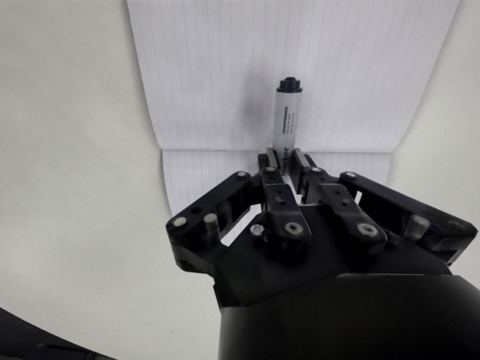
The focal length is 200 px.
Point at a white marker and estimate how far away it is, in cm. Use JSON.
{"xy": [288, 99], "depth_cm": 13.0}
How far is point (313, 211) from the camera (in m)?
0.09
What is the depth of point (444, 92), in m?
0.17
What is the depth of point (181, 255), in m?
0.09
